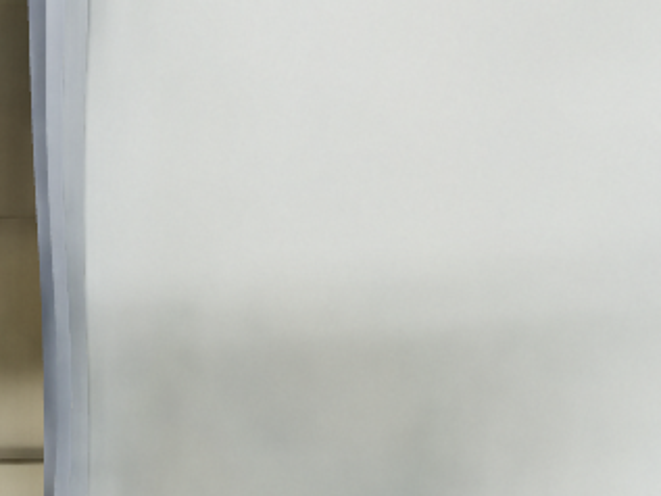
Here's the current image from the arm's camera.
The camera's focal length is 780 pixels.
point (359,115) depth (from camera) = 0.08 metres
point (67,94) depth (from camera) = 0.08 metres
point (255,284) depth (from camera) = 0.08 metres
point (249,242) depth (from camera) = 0.08 metres
point (59,359) depth (from camera) = 0.10 metres
